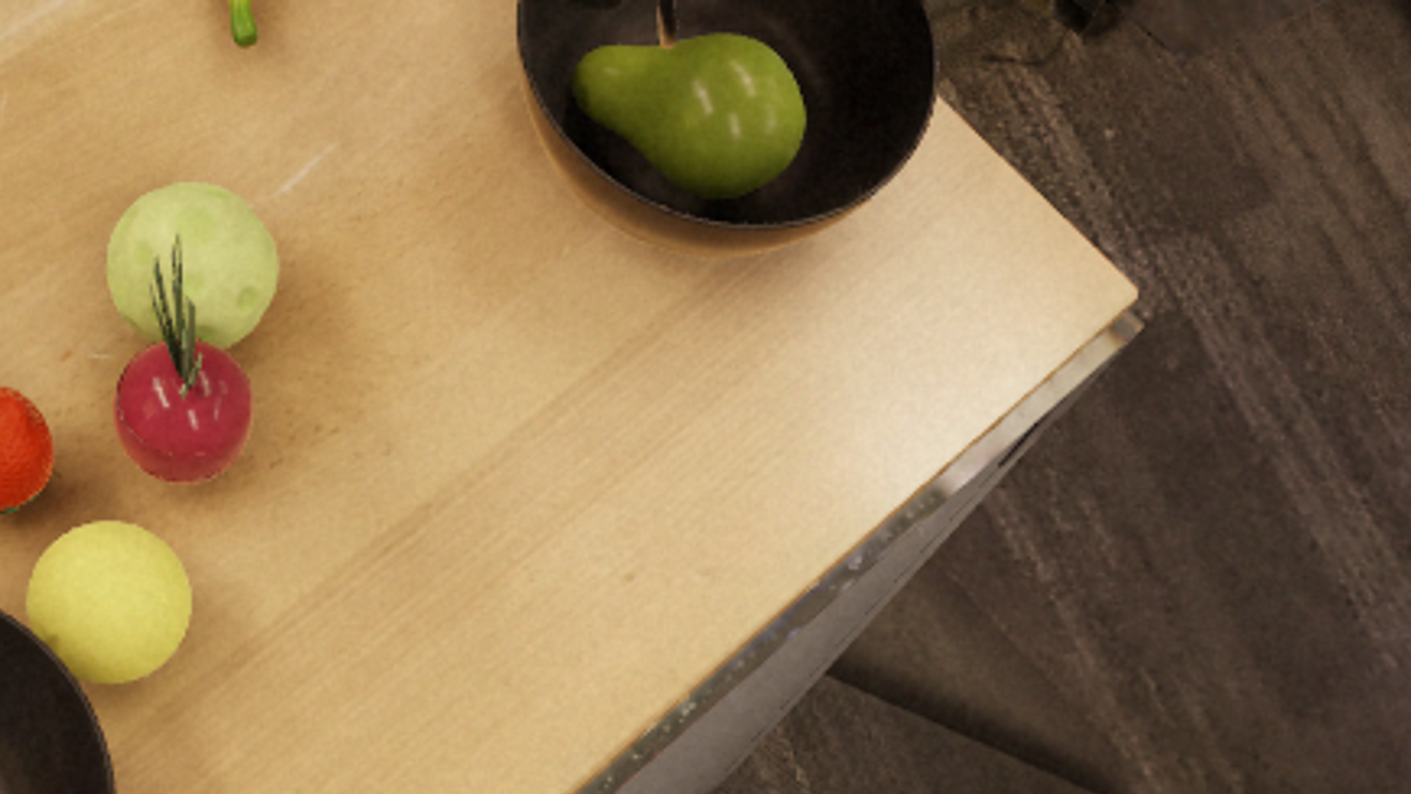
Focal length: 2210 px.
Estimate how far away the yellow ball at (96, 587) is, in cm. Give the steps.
Actual size ≈ 5.8 cm
Opposite edges: (52, 543), (168, 660)
Size in the image = √((168 - 52)² + (660 - 543)²) = 165 px
Depth = focal length · actual size / size in the image = 2210 · 5.8 / 165 = 77.7 cm
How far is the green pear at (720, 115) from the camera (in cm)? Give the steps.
Actual size ≈ 8.0 cm
Opposite edges: (608, 129), (802, 106)
Size in the image = √((802 - 608)² + (129 - 106)²) = 195 px
Depth = focal length · actual size / size in the image = 2210 · 8.0 / 195 = 90.7 cm
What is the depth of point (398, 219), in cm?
90.3
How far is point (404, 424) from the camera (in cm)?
87.2
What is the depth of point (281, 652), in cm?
83.4
